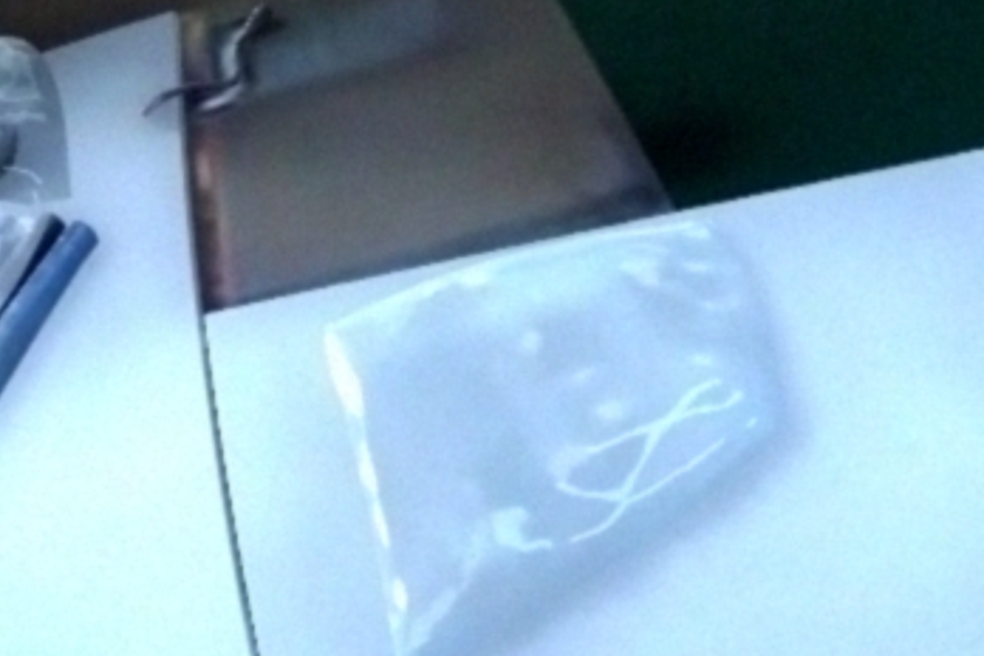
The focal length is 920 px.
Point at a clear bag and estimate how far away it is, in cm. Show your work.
Position in the image: (499, 465)
Endpoints: (365, 494), (782, 389)
Size in pixels = √((782 − 365)² + (494 − 389)²) = 430 px
Physical size ≈ 13.4 cm
Distance from the camera = focal length × physical size ÷ size in pixels = 920 × 13.4 ÷ 430 = 28.7 cm
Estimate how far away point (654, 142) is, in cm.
78.8
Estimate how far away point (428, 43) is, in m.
0.389
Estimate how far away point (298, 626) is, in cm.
25.3
